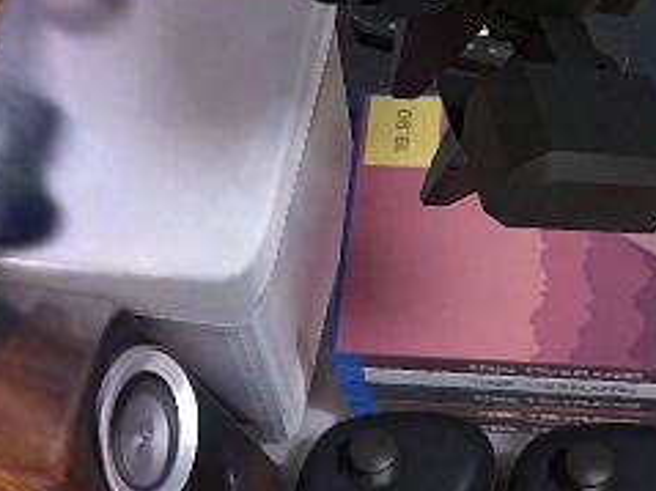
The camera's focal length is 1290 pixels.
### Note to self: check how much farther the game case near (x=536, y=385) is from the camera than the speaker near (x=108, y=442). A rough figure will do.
About 3 in.

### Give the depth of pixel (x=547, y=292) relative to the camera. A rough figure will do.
About 21 in.

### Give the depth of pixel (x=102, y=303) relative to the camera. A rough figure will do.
About 18 in.

